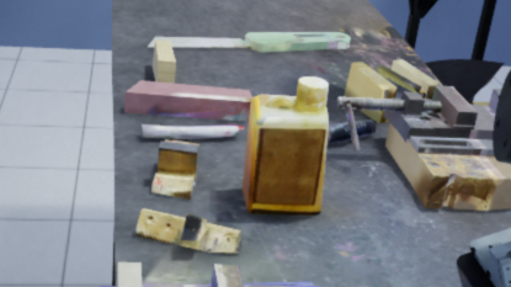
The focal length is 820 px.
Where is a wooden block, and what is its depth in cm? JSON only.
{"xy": [190, 227], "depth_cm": 78.6}
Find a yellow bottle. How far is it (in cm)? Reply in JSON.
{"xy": [285, 155], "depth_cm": 85.4}
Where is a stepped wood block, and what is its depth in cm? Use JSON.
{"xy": [171, 176], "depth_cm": 91.0}
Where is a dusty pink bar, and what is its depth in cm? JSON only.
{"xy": [168, 105], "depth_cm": 107.1}
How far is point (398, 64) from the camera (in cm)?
120.3
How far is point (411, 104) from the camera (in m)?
0.998
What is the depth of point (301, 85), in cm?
84.7
